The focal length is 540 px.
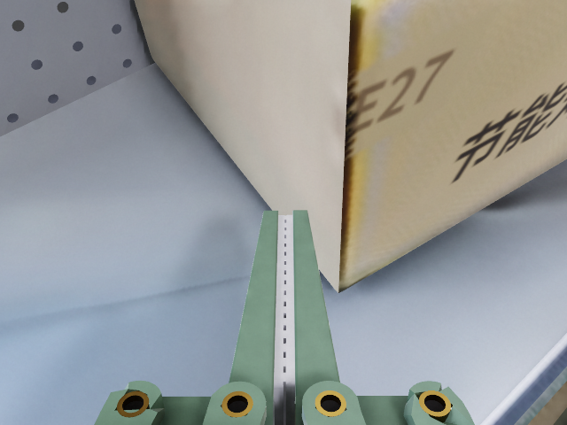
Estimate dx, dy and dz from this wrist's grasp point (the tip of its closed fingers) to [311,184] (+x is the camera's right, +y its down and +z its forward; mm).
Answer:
(10, -21, 24)

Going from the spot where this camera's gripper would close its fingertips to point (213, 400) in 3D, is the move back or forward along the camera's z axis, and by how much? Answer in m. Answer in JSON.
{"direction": "back", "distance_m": 0.071}

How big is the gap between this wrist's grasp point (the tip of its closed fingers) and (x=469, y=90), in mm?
80

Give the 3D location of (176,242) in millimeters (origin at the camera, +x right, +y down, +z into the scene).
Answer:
(-51, 14, 257)

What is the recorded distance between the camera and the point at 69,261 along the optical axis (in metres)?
0.25

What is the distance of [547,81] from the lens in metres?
0.20

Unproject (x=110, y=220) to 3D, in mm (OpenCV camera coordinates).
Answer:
(-85, 4, 264)

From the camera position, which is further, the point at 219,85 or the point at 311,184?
the point at 219,85

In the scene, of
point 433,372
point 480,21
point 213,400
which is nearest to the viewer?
point 213,400

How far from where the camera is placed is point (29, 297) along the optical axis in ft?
0.79

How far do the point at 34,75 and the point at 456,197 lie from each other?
0.776ft

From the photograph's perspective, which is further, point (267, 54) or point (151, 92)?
point (151, 92)

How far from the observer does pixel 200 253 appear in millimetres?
253

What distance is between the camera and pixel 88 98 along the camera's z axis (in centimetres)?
31.3

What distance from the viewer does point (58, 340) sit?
228 mm

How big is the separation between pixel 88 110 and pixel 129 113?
0.080ft

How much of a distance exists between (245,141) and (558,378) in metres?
0.18

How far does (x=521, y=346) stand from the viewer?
227mm

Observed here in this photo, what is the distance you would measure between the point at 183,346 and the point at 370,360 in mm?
79

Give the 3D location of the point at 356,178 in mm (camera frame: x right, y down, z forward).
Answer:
(24, -11, 177)

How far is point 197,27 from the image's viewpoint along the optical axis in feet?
0.74

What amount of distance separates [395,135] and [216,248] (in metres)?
0.12

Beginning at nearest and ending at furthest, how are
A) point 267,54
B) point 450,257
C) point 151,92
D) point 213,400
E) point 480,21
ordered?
point 213,400 < point 480,21 < point 267,54 < point 450,257 < point 151,92

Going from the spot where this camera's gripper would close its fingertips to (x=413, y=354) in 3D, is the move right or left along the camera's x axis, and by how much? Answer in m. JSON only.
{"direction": "right", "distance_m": 0.054}

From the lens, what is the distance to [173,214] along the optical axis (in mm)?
266

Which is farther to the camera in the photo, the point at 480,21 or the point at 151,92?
the point at 151,92

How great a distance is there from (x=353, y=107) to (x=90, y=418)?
157 millimetres
